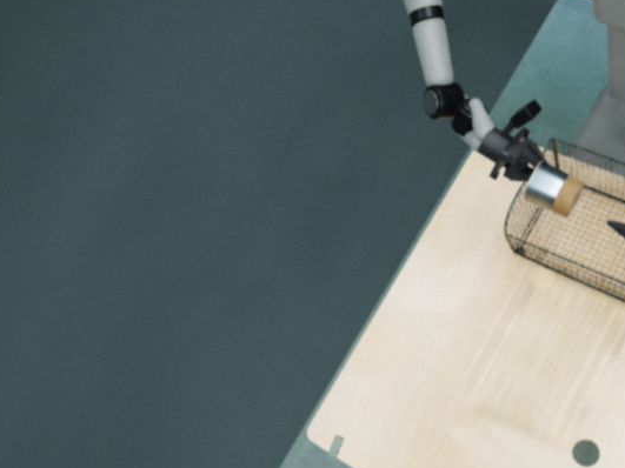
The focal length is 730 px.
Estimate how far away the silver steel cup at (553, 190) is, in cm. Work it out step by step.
Real span: about 9.3 cm
Edge pixels: (529, 179), (576, 202)
Span in the image = sqrt((576 - 529)^2 + (202 - 179)^2) = 52 px
Depth = focal length * real span / span in the image = 730 * 9.3 / 52 = 130.6 cm
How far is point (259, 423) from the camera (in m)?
2.221
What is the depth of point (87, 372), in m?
2.472
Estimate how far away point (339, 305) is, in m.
2.287
